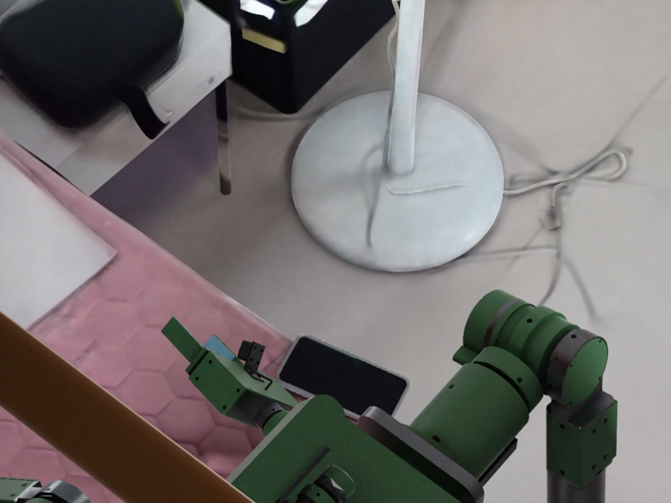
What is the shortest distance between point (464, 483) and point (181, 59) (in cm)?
131.8

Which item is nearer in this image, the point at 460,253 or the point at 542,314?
the point at 542,314

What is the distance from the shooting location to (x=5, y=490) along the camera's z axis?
1884mm

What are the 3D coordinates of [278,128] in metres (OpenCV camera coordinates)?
(-0.101, -0.220, 3.794)

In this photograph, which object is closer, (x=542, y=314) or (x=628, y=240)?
(x=542, y=314)

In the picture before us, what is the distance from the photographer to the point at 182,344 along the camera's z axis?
2.58 m

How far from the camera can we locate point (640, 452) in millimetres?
3450

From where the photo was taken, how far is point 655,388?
3514 mm

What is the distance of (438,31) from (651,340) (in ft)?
2.43

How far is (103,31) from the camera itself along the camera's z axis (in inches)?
126.15

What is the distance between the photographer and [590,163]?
12.280 feet

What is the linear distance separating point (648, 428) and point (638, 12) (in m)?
0.87

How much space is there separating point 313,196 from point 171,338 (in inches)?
43.48

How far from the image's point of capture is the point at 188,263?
3640mm

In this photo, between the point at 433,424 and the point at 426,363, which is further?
the point at 426,363

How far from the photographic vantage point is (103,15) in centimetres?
321.9

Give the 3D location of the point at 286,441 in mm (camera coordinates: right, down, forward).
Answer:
(-46, 178, 1984)

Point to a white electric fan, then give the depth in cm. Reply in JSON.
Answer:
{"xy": [362, 185], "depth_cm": 367.0}
